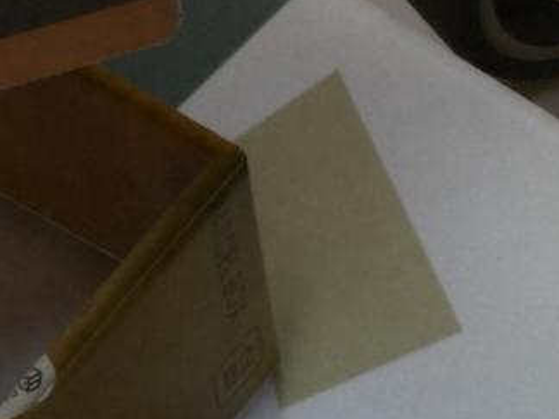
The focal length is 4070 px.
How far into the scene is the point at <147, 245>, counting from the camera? around 92.5cm
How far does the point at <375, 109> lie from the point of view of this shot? around 106.2cm
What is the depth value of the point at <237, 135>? around 106.2cm
